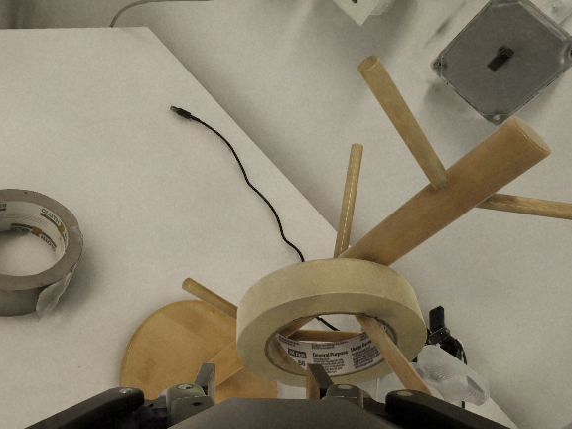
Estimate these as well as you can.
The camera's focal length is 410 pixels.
The separation between the fingertips and the grey duct tape roll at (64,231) measures 0.271 meters.
The remaining forward travel before the fingers are even with the point at (491,24) is 0.211 meters.
For the TCP to aim directly at the point at (491,24), the required in-plane correction is 0.240 meters to the right and 0.297 meters up.
